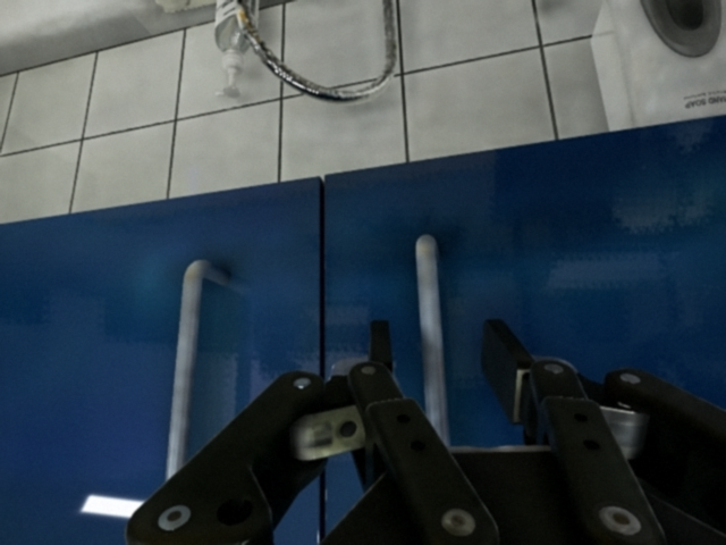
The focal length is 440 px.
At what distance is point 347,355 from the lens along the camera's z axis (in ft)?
0.66

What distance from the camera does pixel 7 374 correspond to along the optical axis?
9.75 inches

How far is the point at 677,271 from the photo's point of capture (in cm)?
17.6

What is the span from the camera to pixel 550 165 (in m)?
0.20

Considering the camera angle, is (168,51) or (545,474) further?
(168,51)

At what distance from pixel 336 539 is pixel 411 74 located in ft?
2.29

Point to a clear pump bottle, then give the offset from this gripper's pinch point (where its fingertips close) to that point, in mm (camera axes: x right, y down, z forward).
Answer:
(237, 59), offset (-221, -354, 504)

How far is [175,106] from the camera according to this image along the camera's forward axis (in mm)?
781

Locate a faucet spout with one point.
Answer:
(337,98)

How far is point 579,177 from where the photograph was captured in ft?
0.64

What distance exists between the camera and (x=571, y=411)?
9.7cm

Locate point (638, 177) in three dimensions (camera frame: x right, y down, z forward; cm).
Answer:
(11.9, -4.1, 18.9)

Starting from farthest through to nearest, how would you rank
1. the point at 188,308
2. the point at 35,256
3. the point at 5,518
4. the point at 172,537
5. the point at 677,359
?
the point at 35,256, the point at 5,518, the point at 188,308, the point at 677,359, the point at 172,537

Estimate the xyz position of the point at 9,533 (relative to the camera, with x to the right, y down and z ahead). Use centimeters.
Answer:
(-17.8, 13.1, 22.1)

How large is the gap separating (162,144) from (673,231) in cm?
78.2

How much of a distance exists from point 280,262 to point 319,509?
0.11 metres

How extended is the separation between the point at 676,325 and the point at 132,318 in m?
0.26

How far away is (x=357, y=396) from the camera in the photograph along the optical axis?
11.2cm

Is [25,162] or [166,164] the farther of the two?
[25,162]
